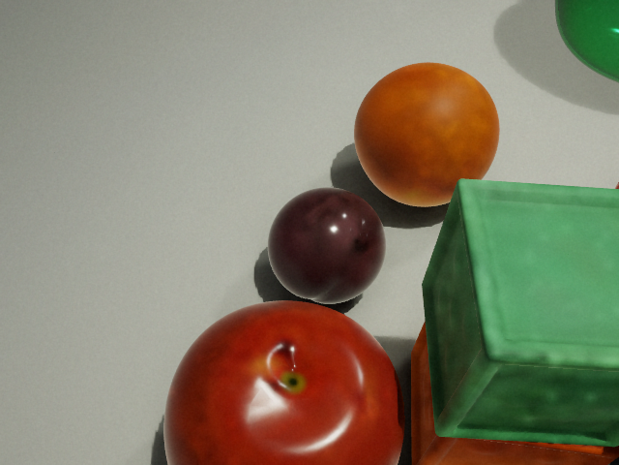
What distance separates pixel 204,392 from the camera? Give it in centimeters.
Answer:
14.7
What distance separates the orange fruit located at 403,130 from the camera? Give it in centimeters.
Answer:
24.0
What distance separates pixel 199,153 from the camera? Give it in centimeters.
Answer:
31.0
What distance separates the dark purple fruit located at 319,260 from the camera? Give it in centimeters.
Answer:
21.3
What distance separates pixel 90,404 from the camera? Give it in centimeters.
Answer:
21.5
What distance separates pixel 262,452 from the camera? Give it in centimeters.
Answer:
13.8
